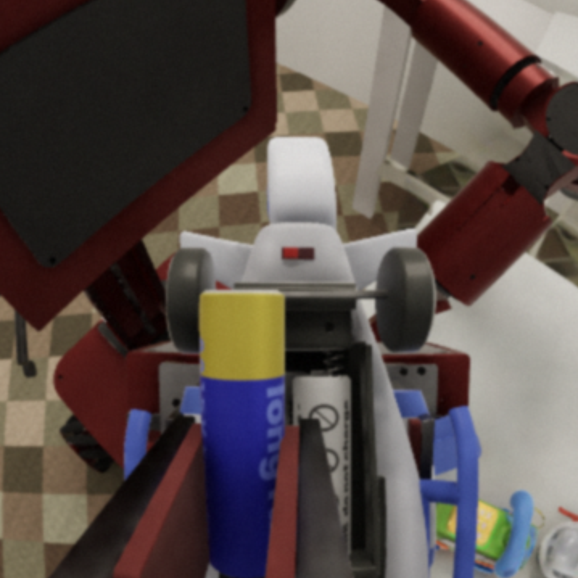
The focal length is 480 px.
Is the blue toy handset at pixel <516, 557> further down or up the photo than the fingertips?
down
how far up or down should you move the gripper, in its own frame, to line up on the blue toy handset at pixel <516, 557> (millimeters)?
247 down
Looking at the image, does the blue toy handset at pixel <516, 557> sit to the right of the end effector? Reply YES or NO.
YES
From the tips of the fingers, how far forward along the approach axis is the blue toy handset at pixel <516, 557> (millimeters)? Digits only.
245
